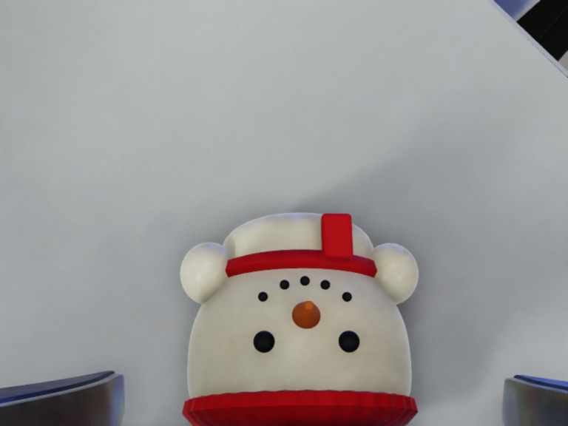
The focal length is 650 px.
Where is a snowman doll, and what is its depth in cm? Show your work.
Pixel: (266, 311)
Edges: (195, 319), (403, 319)
Span in the image = 403 - 195 = 208 px
True span ~ 4.5 cm
Depth = focal length * true span / span in the image = 650 * 4.5 / 208 = 14.1 cm
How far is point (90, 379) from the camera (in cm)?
12.0
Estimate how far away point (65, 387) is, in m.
0.107
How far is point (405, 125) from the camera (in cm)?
17.8
